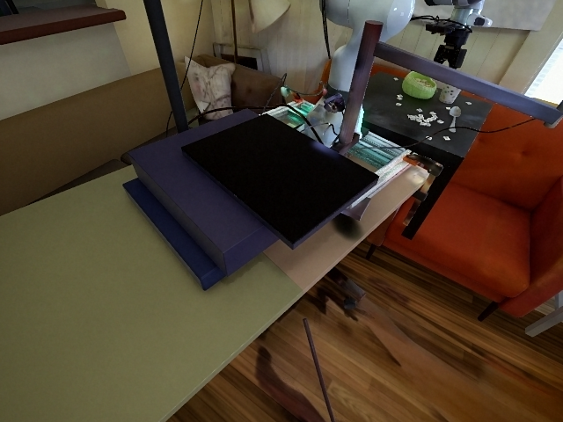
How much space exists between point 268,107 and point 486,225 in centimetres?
116.9

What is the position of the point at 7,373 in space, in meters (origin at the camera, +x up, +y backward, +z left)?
(-0.257, -0.429, 0.434)

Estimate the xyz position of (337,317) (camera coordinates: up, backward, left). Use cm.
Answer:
(-56.2, -142.4, -29.4)

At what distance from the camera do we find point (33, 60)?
1.310m

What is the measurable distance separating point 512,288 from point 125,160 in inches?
80.32

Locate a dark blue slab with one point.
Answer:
(144, 205)

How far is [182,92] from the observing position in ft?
6.098

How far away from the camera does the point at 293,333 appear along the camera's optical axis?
4.470 ft

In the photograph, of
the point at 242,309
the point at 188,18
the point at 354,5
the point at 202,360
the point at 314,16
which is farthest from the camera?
the point at 188,18

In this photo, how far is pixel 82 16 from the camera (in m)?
1.349

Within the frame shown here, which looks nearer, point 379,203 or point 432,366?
point 379,203

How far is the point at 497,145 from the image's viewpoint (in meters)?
1.366

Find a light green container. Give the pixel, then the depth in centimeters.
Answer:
[418,89], 119.0 centimeters

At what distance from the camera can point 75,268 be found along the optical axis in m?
0.561

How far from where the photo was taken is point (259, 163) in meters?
0.583

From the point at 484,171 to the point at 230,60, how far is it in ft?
6.254

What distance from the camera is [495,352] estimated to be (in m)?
1.330

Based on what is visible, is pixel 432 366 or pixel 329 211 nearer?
pixel 329 211

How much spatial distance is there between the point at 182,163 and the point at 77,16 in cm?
138.1
